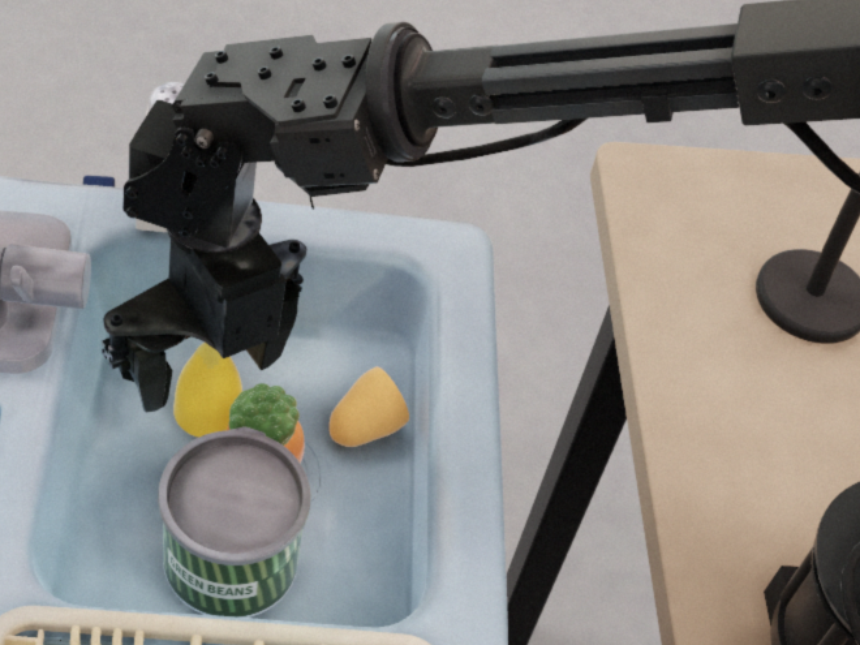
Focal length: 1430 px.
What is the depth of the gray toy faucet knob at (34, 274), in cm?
62.0
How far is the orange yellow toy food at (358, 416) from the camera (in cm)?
68.9
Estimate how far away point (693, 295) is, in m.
0.892
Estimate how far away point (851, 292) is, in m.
0.894
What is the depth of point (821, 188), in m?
0.963
